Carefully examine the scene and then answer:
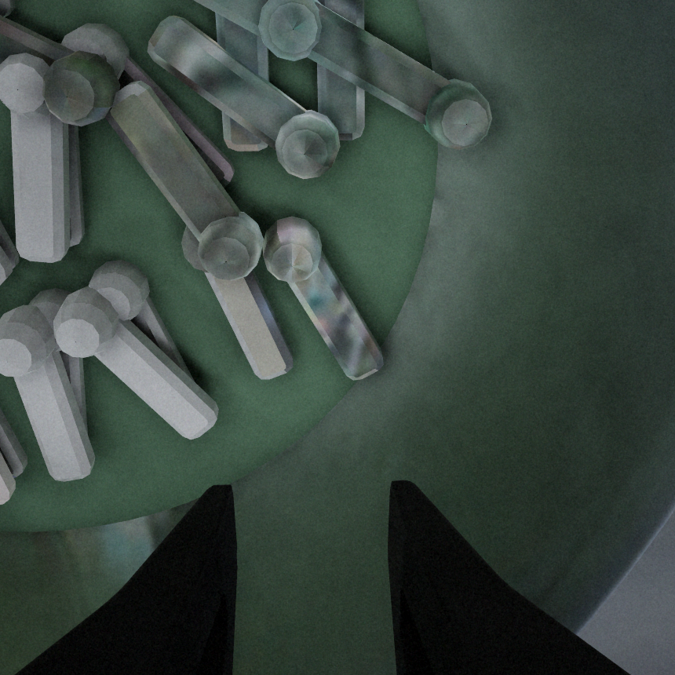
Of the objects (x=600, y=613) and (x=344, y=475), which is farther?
(x=600, y=613)

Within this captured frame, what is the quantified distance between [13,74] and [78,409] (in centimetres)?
8.7

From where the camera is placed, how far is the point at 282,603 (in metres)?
0.217

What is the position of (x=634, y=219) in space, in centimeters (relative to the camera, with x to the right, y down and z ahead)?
(5.6, -2.2, 15.5)

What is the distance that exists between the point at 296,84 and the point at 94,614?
14.6cm

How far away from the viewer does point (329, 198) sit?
8.10 inches

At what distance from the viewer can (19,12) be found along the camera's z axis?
0.185m

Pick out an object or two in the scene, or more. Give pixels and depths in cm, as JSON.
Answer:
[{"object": "knobbed block", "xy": [230, 241], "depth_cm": 17.8}]

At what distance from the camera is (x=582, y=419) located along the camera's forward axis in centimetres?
16.8

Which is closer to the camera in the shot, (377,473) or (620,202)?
(620,202)

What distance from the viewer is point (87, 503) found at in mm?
241

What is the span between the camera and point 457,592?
0.080m

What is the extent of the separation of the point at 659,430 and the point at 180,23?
0.128m

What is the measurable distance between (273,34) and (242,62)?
19mm

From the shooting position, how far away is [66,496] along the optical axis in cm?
23.9

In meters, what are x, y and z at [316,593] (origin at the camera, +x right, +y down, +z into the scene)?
(-0.005, 0.066, 0.213)

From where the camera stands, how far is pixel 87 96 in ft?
0.538

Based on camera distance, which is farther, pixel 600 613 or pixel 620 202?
pixel 600 613
